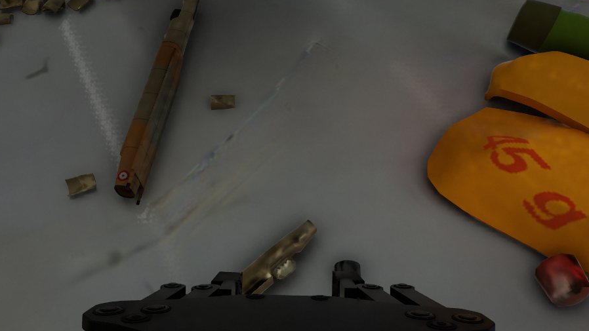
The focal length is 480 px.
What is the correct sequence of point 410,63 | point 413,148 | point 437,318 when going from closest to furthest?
point 437,318 < point 413,148 < point 410,63

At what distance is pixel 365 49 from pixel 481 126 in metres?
0.097

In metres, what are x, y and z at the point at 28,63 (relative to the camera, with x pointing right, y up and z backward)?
(-0.179, 0.069, -0.316)

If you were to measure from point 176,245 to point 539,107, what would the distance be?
8.64 inches

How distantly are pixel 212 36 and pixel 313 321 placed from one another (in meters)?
0.269

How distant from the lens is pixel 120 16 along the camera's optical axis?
34.2 centimetres

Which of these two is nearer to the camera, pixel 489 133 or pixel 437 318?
pixel 437 318

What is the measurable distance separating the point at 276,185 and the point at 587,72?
0.647 ft

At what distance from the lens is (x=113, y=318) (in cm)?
9.9

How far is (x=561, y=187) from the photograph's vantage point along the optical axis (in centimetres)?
24.7

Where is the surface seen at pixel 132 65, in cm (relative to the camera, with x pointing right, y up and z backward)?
(-10.8, 6.7, -31.7)

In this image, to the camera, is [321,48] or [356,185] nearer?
[356,185]

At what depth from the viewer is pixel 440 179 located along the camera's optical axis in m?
0.263

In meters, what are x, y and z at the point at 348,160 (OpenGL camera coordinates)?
(0.032, 0.003, -0.280)

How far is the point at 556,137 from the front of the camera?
26.4cm

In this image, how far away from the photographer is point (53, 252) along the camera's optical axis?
0.810 ft

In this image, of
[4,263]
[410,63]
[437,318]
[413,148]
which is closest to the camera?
[437,318]

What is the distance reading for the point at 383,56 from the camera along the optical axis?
325mm

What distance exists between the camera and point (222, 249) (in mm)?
250

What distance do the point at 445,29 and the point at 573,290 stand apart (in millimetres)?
194

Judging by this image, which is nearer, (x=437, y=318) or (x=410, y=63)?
(x=437, y=318)

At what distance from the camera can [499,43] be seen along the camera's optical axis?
1.092 ft

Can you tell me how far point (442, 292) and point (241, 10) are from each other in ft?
0.772
